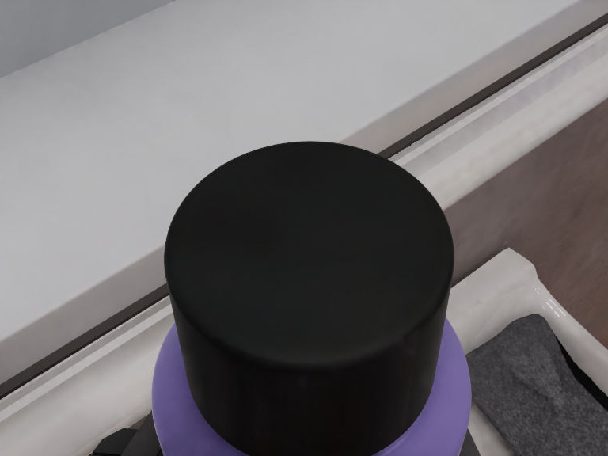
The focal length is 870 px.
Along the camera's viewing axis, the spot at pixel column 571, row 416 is 699 mm out.
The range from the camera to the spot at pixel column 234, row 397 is 92 mm.
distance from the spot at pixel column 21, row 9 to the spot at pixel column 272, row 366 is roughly 226 mm
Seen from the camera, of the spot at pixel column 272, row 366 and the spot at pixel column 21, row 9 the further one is the spot at pixel column 21, row 9.
